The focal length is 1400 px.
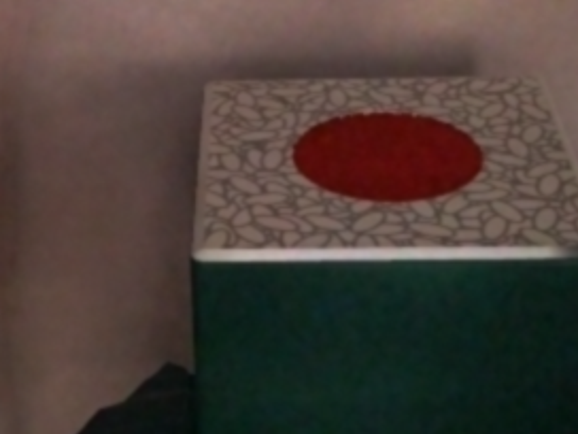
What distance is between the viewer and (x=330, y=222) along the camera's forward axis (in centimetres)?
12.5

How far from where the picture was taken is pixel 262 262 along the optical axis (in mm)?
121

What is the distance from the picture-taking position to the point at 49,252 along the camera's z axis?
0.173 metres

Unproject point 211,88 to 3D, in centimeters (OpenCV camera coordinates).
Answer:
(-0.8, -1.4, 14.9)

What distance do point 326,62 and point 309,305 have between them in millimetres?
45

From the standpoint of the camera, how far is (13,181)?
16.7 cm

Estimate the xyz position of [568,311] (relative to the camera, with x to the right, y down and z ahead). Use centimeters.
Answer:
(2.5, 0.8, 12.4)

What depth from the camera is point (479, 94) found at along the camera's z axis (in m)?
0.148

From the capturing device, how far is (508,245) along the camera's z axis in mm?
122

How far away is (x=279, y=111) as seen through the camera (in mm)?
144

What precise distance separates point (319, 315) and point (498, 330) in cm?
1.6

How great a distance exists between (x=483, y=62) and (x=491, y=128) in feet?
0.073

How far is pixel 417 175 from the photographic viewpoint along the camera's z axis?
13.3 cm
